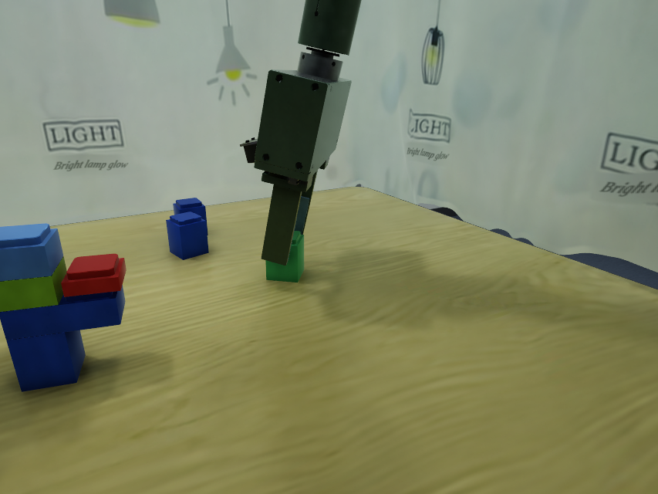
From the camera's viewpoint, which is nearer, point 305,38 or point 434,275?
point 305,38

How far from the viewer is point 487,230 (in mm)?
581

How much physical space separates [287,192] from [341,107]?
0.346ft

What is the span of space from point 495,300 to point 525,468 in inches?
7.44

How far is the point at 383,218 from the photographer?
2.038 feet

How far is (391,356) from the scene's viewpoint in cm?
31.6

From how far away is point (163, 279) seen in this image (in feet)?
1.396

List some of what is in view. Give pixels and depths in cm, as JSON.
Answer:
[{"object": "red brick", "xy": [96, 276], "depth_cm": 26.1}, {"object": "dark blue brick", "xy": [187, 235], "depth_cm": 46.6}]

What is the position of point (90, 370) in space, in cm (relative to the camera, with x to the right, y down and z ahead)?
(-16.3, 8.4, 29.1)

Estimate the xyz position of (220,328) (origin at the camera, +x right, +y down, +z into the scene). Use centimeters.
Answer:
(-8.7, 6.5, 34.4)

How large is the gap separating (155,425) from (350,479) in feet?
0.378

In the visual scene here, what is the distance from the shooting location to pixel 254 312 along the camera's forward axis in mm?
368

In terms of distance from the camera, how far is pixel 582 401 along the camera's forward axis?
0.277m

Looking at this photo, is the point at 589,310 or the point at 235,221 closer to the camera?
the point at 589,310

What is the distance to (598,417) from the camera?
0.866 ft

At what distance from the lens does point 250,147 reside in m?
0.386

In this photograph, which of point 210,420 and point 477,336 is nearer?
point 210,420

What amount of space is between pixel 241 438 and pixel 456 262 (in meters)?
0.317
